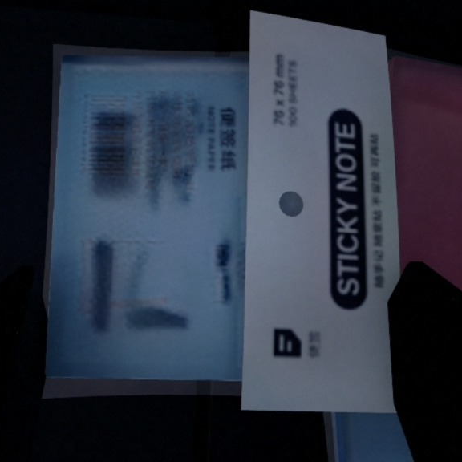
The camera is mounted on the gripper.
Q: Across, is the blue sticky note pack @ (221,291) bigger than 20 centimetres?
A: nope
